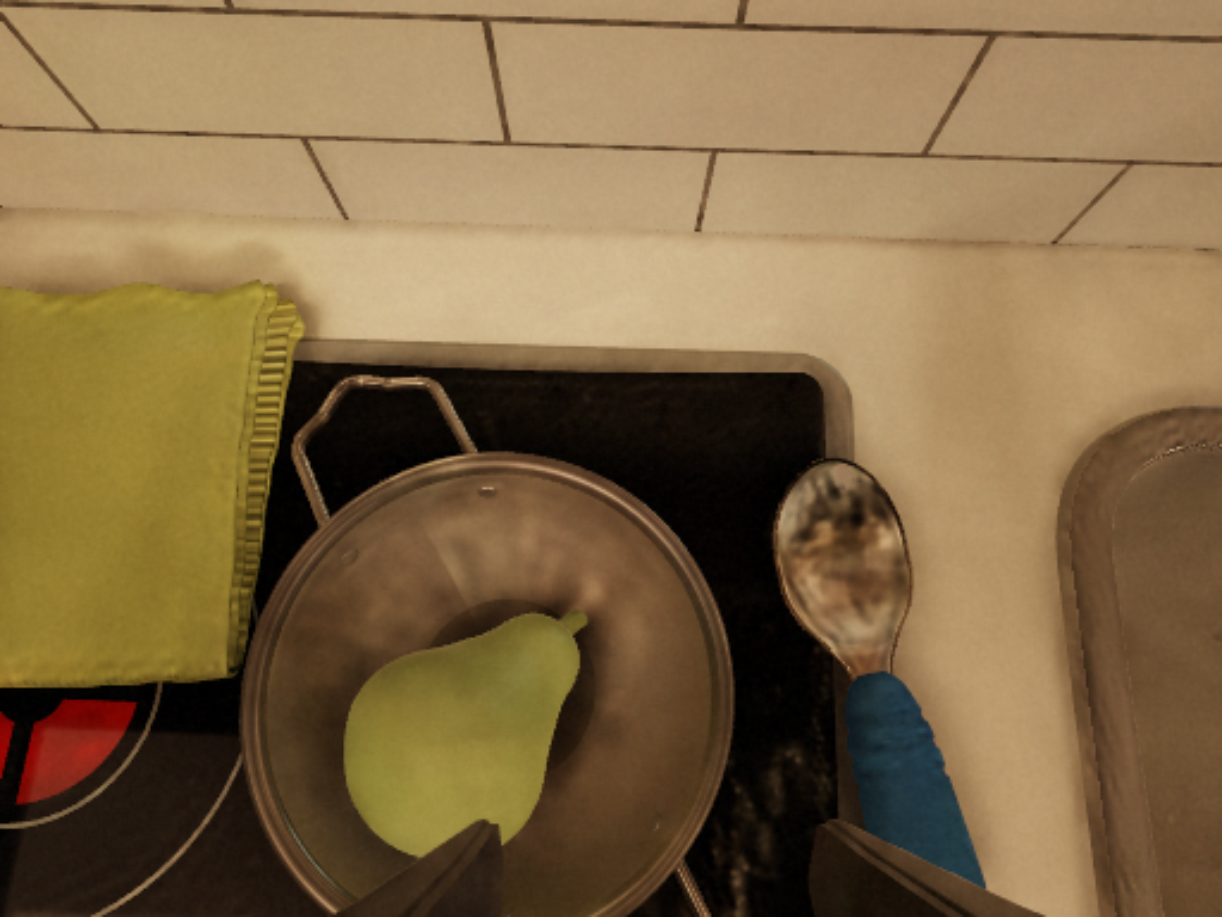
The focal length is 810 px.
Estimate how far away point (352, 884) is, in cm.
15.1
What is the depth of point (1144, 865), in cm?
17.6
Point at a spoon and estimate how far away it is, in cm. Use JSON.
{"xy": [869, 564], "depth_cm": 19.2}
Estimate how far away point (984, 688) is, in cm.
19.1
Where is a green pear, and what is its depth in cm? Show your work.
Position in the image: (468, 705)
Edges: (360, 690), (548, 748)
Size in the image = √((548 - 360)² + (748 - 690)²) = 197 px
True size ≈ 3.7 cm
Distance from the camera = focal length · true size / size in the image = 810 · 3.7 / 197 = 15.2 cm
